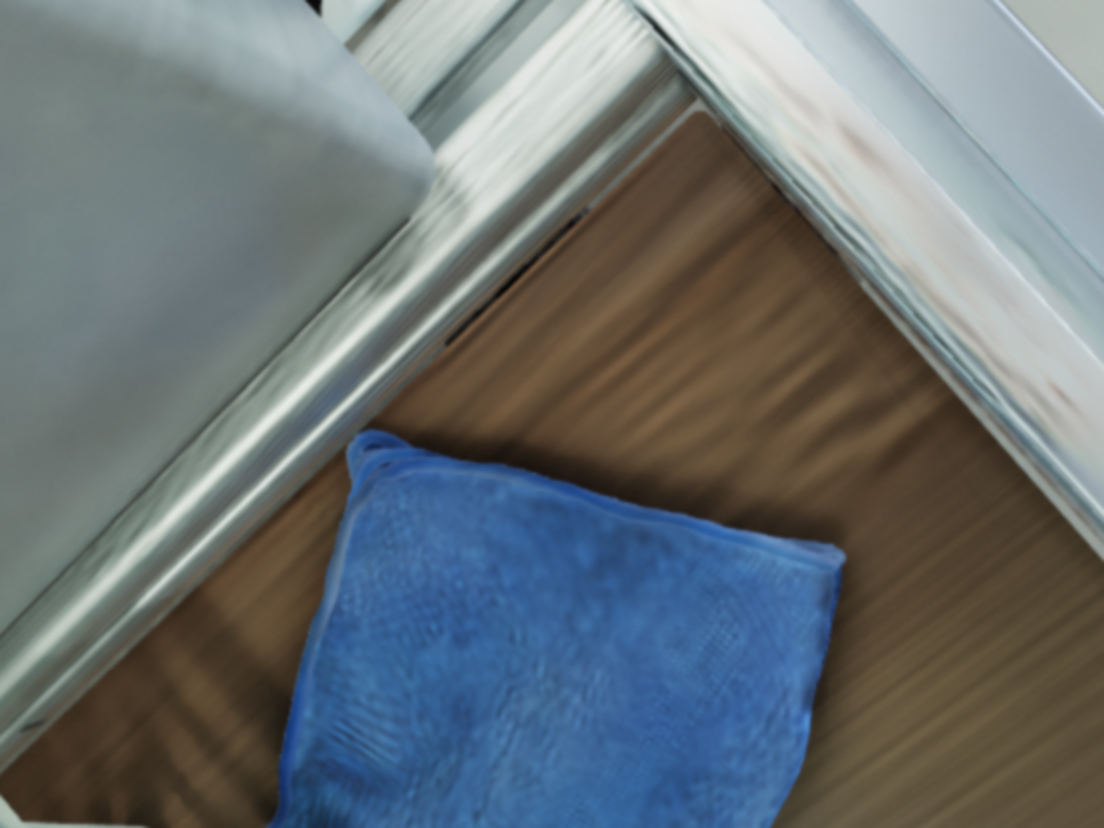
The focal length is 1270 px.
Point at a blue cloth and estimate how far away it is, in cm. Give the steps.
Pixel: (578, 660)
Endpoints: (297, 674), (786, 796)
Apparent size = √((786 − 297)² + (796 − 674)²) = 504 px
Physical size ≈ 10.1 cm
Distance from the camera = focal length × physical size / apparent size = 1270 × 10.1 / 504 = 25.5 cm
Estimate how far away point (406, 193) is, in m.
0.21
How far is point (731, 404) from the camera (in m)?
0.24
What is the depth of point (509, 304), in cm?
25.3
